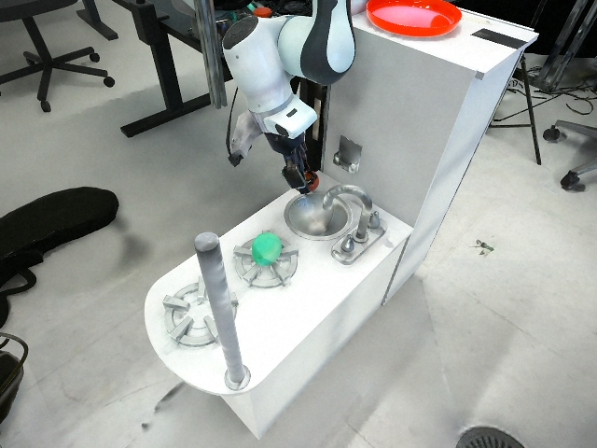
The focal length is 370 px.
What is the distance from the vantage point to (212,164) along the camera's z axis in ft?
5.570

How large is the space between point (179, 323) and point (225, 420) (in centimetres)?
45.0

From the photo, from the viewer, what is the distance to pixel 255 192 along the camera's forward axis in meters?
1.580

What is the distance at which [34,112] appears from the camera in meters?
1.945

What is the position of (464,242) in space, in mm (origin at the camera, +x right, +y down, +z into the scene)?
(639, 70, 1427)

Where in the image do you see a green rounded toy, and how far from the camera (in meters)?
[264, 243], 0.733 meters

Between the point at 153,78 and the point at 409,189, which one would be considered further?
the point at 153,78

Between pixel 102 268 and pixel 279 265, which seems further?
pixel 102 268

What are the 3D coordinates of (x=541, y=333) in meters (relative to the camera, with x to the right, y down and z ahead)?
(0.775, 0.350, 1.179)

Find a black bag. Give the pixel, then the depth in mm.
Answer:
(72, 218), 1350 mm

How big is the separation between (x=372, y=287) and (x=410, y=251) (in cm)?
17.5

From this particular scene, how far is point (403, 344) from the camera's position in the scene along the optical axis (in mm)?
1141

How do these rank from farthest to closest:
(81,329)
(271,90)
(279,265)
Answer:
(81,329) > (279,265) > (271,90)

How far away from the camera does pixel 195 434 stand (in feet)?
3.156

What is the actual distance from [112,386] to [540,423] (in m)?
1.181

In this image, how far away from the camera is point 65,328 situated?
3.766 feet

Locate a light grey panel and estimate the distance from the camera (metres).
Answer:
(329, 87), 0.819 metres

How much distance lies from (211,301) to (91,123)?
1.846 metres

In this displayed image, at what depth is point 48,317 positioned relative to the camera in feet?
3.836

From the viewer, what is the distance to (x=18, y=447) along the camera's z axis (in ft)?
3.056
